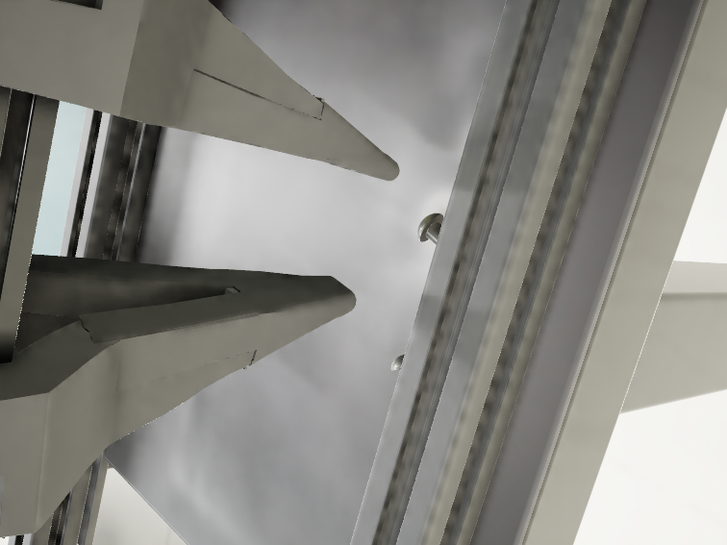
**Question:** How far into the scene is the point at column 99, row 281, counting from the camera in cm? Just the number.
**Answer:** 16.2

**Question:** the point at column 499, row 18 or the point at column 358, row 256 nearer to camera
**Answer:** point at column 499, row 18

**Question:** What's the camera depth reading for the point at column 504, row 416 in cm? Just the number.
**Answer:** 18.2

